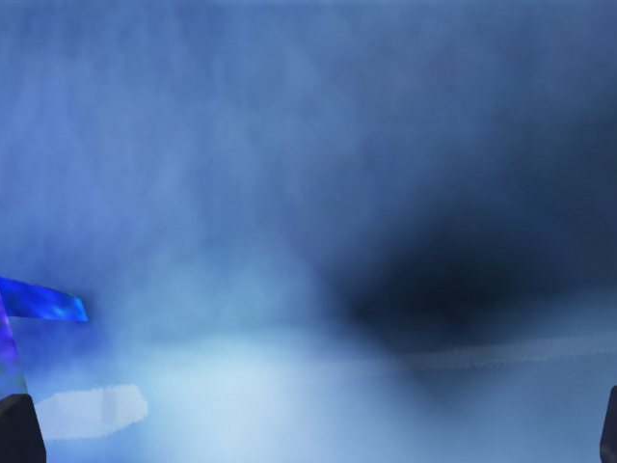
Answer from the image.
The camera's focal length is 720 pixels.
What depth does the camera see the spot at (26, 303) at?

Somewhere near 65.5cm.

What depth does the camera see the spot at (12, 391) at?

Somewhere near 54.9cm.

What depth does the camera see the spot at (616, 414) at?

Somewhere near 10.8cm.

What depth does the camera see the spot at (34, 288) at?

Somewhere near 68.1cm.

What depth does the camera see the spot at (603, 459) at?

Somewhere near 11.3cm.

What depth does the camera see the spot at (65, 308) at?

Somewhere near 71.4cm.

